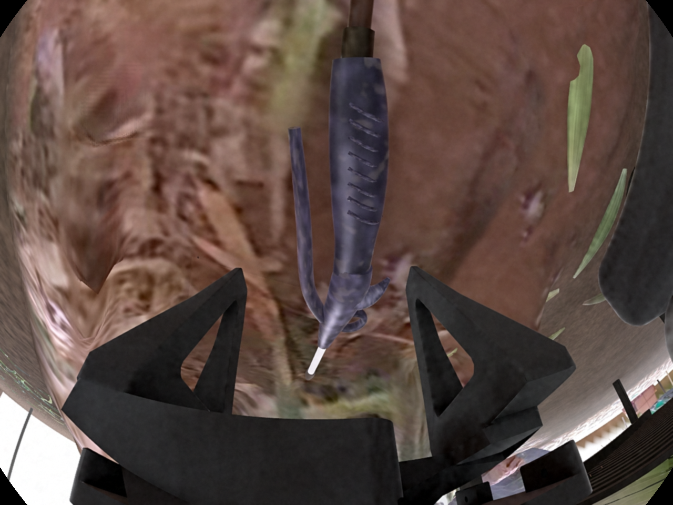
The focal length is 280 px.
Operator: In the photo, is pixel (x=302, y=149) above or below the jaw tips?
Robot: Pixel (x=302, y=149) appears above the jaw tips in the photo.
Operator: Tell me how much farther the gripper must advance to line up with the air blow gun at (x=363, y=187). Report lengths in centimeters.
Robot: Looks like 2.9 cm.
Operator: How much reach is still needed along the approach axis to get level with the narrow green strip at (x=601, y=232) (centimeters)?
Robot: 5.0 cm in the pointing direction.
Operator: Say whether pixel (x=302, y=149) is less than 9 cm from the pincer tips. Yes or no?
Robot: Yes
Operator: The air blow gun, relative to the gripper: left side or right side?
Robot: Right, as far as I can tell.
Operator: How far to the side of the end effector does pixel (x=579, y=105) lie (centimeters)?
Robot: Approximately 16.3 cm right.
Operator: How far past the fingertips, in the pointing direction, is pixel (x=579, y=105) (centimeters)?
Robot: 4.9 cm along the approach axis.
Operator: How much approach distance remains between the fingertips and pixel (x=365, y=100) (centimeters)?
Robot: Around 3.3 cm forward.
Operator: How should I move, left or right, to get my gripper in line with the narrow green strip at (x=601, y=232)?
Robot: It's right for the narrow green strip at (x=601, y=232).
